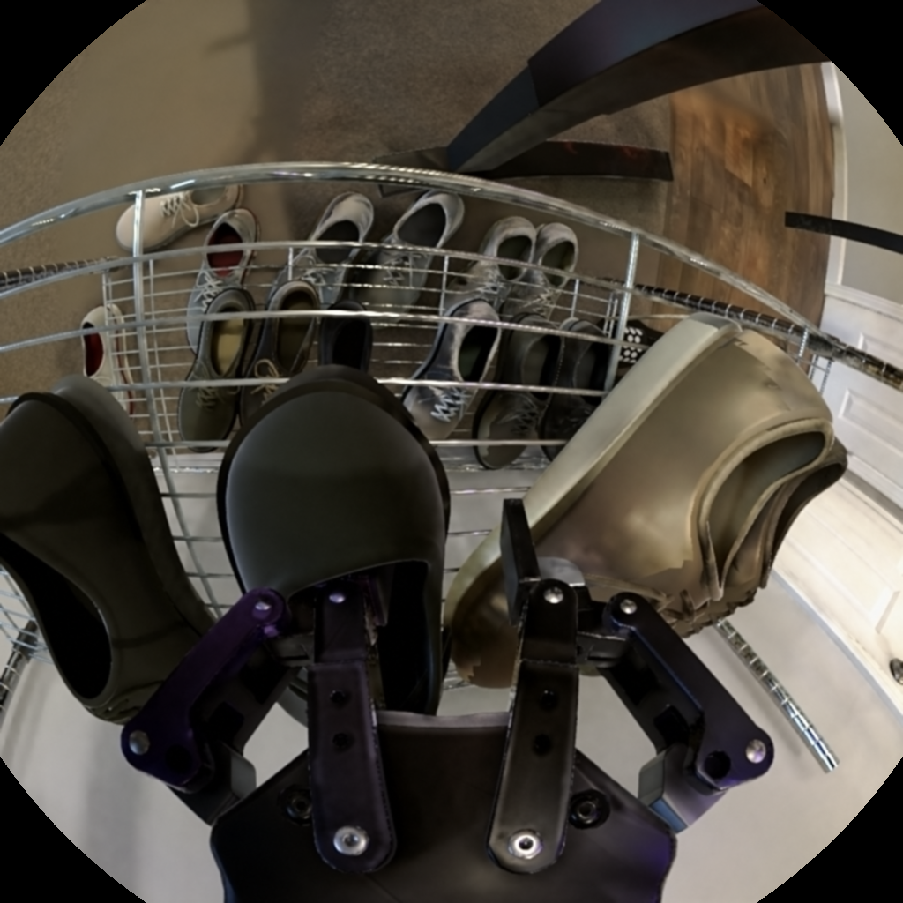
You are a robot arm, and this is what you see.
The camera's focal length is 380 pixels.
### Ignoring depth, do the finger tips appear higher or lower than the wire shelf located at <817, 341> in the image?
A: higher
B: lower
B

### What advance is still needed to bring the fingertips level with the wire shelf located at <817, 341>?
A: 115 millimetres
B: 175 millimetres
B

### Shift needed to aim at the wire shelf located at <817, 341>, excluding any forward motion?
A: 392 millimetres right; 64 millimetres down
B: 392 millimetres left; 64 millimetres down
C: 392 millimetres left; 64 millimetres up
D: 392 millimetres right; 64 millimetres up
D

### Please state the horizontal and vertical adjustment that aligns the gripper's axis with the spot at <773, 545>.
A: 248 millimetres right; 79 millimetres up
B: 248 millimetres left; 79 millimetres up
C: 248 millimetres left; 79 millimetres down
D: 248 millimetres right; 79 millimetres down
D

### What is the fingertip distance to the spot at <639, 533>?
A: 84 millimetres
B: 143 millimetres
A

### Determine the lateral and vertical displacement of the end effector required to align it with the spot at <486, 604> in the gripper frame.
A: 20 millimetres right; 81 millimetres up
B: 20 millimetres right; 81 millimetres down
B

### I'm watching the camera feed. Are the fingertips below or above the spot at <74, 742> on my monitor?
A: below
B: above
B

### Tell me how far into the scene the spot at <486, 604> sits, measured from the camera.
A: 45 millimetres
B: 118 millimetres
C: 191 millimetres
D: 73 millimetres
C

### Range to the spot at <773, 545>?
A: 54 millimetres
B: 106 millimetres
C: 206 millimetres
C

